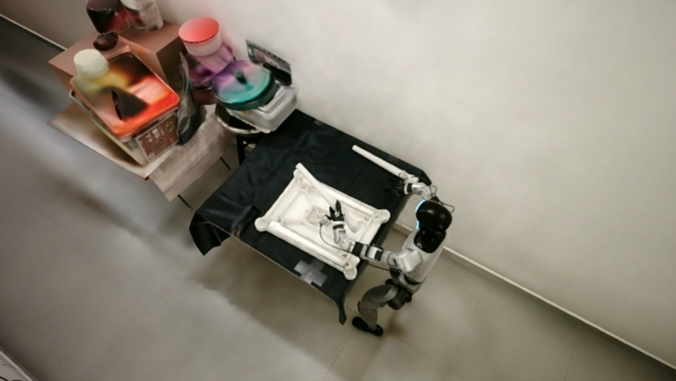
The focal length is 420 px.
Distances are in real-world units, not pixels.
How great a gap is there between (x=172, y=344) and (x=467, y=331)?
6.052ft

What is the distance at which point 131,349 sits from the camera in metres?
2.604

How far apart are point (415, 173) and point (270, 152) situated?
0.853 metres

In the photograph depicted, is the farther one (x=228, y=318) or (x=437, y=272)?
(x=437, y=272)

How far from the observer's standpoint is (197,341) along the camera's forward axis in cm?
263.0

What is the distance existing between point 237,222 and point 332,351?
1028 mm

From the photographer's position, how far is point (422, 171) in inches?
95.50

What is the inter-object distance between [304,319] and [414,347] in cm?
70.9

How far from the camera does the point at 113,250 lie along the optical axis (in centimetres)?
298.1

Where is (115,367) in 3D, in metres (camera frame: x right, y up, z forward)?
(-1.340, -1.064, 2.547)

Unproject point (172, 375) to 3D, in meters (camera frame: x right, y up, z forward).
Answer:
(-0.990, -1.101, 2.521)

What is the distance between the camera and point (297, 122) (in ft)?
8.579

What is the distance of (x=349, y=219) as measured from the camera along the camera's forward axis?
79.75 inches

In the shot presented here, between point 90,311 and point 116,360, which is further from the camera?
point 90,311

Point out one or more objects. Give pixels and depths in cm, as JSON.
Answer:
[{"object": "thin rectangular panel", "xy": [282, 69], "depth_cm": 236.6}, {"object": "white table leg", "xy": [312, 180], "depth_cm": 198.8}, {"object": "pot lid", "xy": [239, 87], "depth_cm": 232.1}]

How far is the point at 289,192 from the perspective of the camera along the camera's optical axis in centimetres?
232.3

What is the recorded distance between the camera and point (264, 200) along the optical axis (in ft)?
7.537
